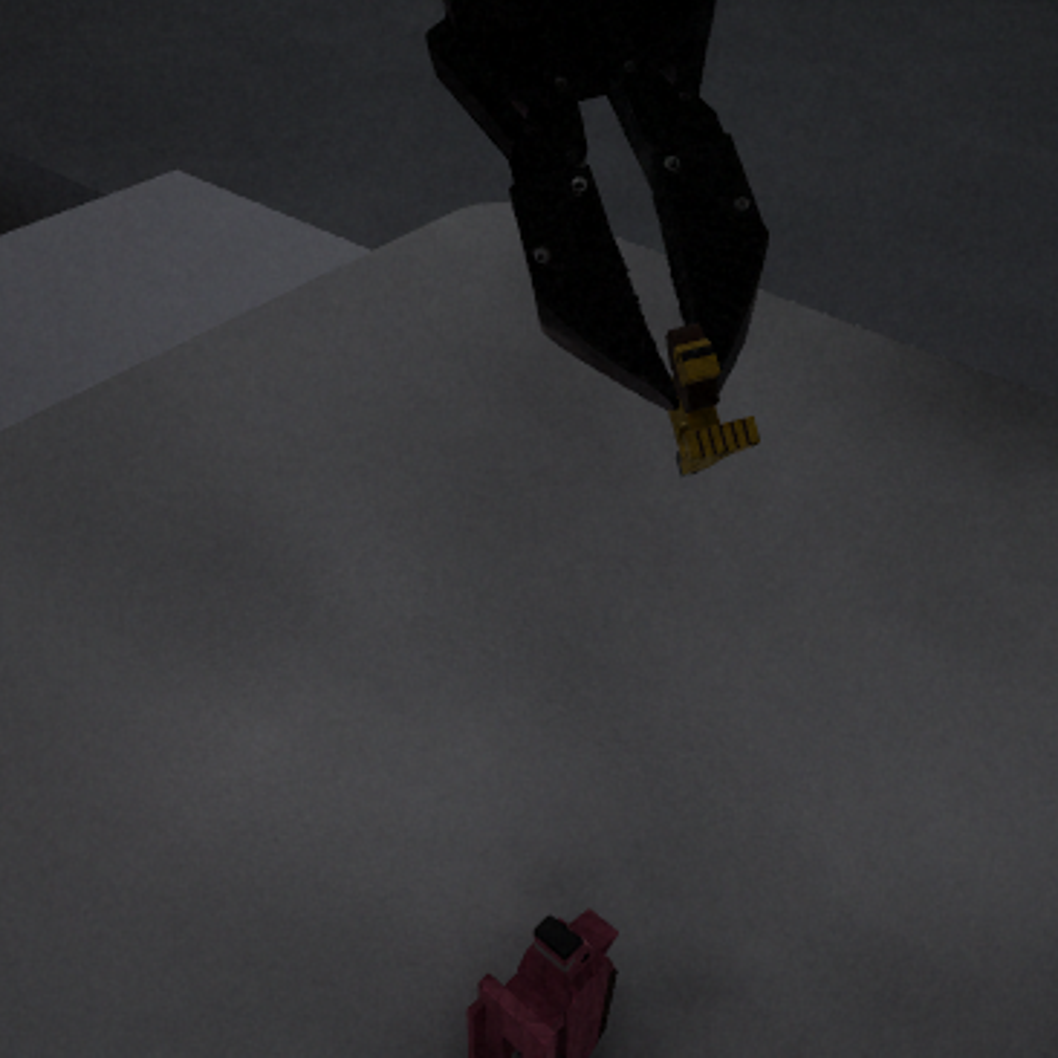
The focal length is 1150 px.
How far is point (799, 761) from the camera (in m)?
0.397
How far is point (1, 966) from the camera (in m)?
0.329
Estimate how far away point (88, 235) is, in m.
1.396
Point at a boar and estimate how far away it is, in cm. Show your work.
Location: (570, 966)
Endpoints: (479, 982), (614, 982)
Span in the image = 614 - 479 = 135 px
Physical span: about 3.6 cm
Depth = focal length * physical span / span in the image = 1150 * 3.6 / 135 = 30.7 cm
